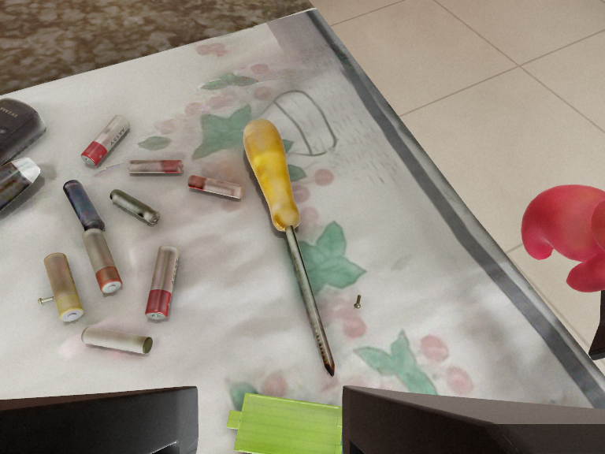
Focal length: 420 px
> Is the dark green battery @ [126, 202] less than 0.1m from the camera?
No
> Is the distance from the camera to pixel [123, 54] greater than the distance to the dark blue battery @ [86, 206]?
Yes
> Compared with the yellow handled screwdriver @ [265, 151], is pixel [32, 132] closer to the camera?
No
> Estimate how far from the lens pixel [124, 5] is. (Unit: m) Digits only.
0.475
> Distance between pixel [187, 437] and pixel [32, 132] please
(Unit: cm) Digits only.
36.3
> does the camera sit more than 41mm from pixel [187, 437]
Yes
